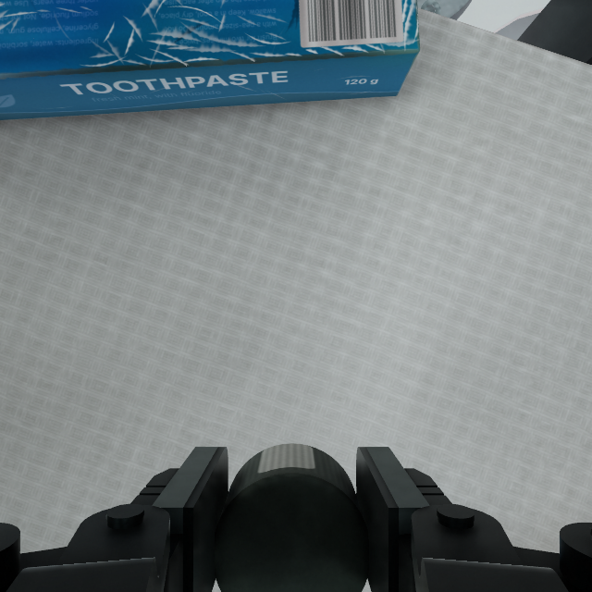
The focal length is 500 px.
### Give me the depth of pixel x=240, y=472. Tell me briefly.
About 11.3 cm from the camera.

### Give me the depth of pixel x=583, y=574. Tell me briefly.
About 6.1 cm from the camera.

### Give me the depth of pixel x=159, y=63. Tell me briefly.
About 19.3 cm from the camera.

